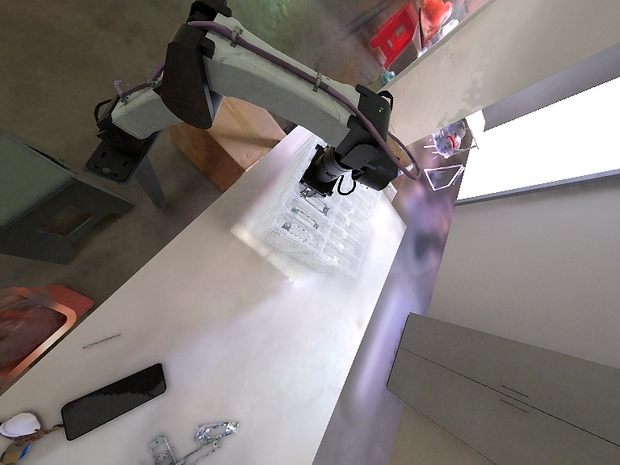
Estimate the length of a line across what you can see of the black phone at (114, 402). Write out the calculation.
Real size ≈ 7.9 cm
Endpoints: (106, 385), (121, 415)
Size in pixels = √((121 − 106)² + (415 − 385)²) = 34 px
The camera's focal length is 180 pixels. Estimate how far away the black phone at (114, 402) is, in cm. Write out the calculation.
Distance = focal length × real size ÷ size in pixels = 180 × 7.9 ÷ 34 = 41.8 cm
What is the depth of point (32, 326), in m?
0.654
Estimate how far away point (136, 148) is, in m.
0.457
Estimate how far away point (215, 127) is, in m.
0.848
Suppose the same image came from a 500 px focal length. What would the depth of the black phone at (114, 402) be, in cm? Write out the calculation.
Distance = focal length × real size ÷ size in pixels = 500 × 7.9 ÷ 34 = 116.2 cm
